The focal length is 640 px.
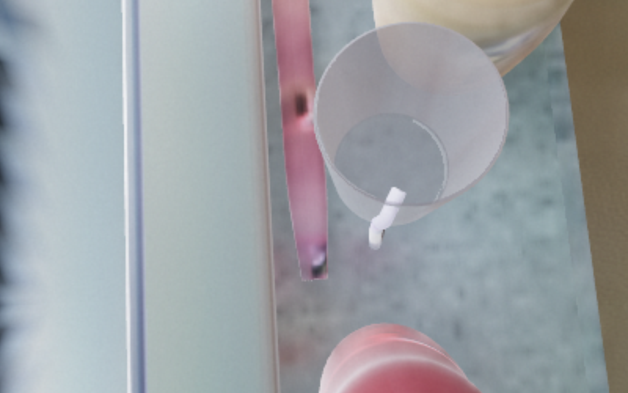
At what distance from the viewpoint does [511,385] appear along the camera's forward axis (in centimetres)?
23.6

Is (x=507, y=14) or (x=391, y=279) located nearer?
(x=507, y=14)

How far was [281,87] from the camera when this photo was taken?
24.4 centimetres

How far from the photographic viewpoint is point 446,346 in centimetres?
23.9

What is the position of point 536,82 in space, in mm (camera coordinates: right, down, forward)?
(84, -43, 252)

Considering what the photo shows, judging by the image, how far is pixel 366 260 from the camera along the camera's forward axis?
245mm

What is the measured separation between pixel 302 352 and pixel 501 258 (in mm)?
81

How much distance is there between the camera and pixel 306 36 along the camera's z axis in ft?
0.807

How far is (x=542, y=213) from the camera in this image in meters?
0.244

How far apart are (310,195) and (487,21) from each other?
89 mm

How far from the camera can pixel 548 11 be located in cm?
17.8

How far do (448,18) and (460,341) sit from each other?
120 mm

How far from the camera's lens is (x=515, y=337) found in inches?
9.40

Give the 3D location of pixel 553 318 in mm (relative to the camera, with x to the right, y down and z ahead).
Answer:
(85, 43, 239)

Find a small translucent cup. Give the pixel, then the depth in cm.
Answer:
(441, 104), 22.1 cm

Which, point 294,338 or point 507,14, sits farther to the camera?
point 294,338

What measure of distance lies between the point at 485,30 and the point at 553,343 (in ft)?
0.393
